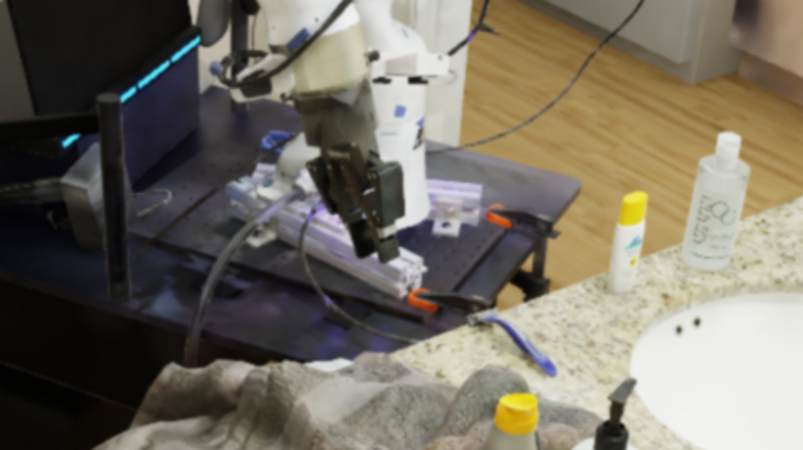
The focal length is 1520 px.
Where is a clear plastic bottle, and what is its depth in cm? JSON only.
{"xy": [719, 210], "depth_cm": 171.3}
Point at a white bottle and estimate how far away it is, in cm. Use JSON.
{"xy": [624, 237], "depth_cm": 165.2}
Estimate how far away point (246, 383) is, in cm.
139.0
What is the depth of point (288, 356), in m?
1.740
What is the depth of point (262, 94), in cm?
139.6
